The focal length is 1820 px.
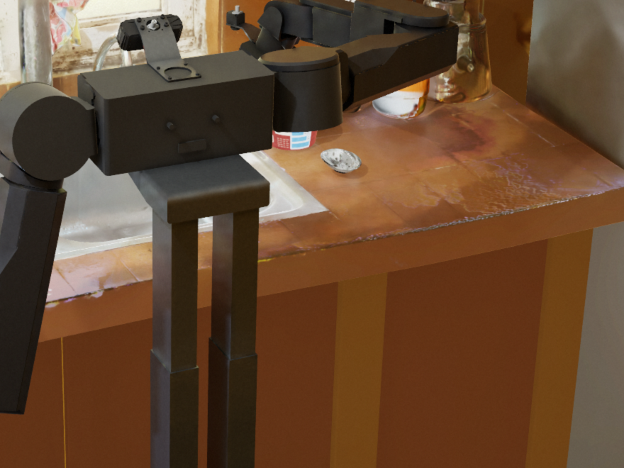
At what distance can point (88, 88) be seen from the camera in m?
2.530

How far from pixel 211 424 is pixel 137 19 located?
62.6 centimetres

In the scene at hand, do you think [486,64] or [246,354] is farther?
[486,64]

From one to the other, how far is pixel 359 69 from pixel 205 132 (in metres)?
0.296

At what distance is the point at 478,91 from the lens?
11.612 ft

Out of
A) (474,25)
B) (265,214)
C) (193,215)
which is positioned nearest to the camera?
(193,215)

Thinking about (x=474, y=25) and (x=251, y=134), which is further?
(x=474, y=25)

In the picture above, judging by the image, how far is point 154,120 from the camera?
2534mm

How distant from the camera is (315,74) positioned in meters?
2.632

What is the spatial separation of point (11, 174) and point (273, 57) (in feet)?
1.421

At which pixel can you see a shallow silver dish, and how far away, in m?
(349, 162), 3.243 m

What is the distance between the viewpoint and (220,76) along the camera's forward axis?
8.455 feet

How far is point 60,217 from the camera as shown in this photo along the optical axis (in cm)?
254.5

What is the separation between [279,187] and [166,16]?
611 mm

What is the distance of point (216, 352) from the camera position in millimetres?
2697

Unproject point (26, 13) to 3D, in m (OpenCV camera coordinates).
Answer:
(-0.501, -0.388, 3.171)

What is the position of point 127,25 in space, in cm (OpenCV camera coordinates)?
(-26.8, -30.2, 262.6)

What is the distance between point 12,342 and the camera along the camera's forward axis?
2547 mm
